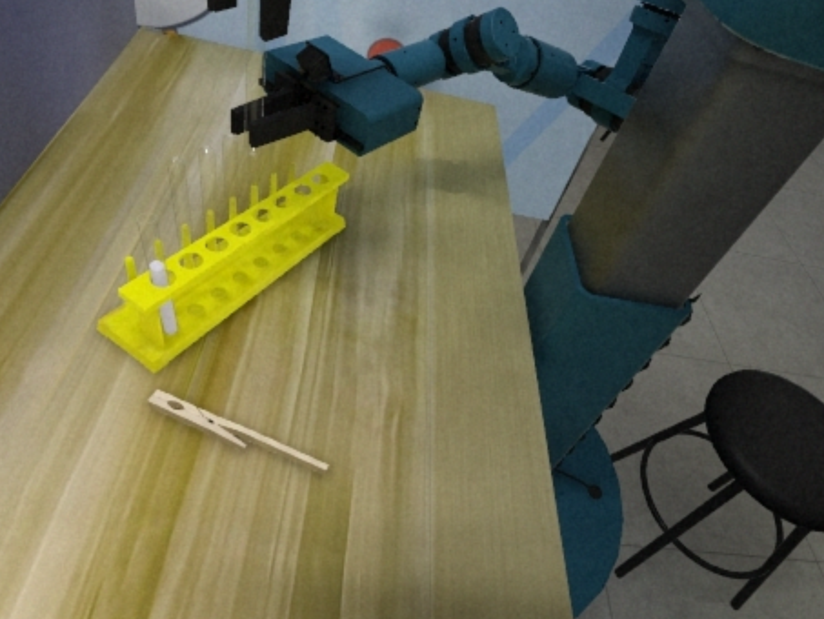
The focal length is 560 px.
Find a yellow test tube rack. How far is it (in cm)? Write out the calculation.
Pixel: (261, 257)
Edges: (110, 338), (334, 165)
Size in the image = sqrt((334 - 110)^2 + (338 - 165)^2) = 283 px
True size ≈ 30.4 cm
Depth = focal length * true size / size in the image = 560 * 30.4 / 283 = 60.2 cm
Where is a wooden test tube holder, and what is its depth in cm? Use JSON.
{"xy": [197, 421], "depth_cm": 51.0}
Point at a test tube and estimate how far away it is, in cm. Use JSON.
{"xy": [151, 252], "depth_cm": 48.3}
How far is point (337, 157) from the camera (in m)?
0.85
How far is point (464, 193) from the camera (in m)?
0.87
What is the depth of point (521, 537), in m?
0.52
